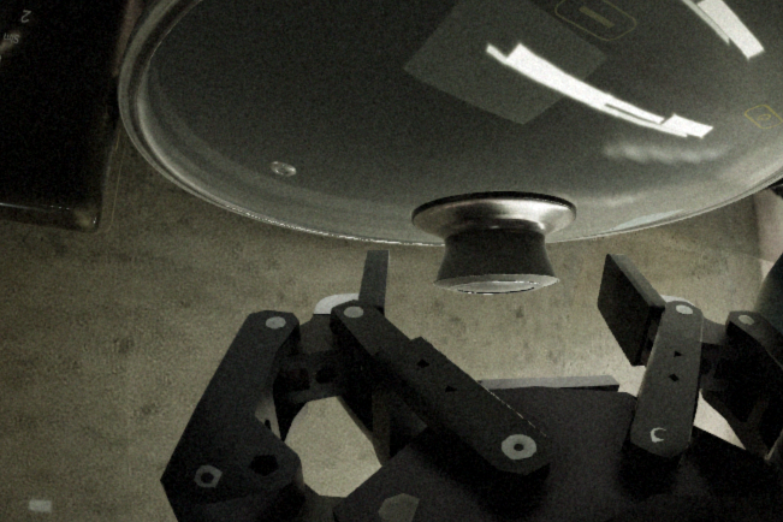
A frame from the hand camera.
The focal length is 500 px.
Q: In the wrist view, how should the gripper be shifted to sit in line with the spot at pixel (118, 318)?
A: For the TCP to aim directly at the spot at pixel (118, 318), the required in-plane correction is 185 millimetres left and 51 millimetres down.
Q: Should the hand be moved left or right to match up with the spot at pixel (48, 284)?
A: Aligning the TCP with the spot at pixel (48, 284) requires a shift to the left.
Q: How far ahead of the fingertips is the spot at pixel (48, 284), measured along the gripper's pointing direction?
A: Only counting the approach direction, the spot at pixel (48, 284) is forward of the fingertip plane by 28 millimetres.
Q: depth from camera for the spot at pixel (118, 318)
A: The distance from the camera to the spot at pixel (118, 318) comes out to 225 millimetres.
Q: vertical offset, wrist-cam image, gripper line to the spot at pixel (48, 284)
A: In the eye-in-hand camera, the up/down gap between the gripper's aim and the spot at pixel (48, 284) is 27 millimetres down.
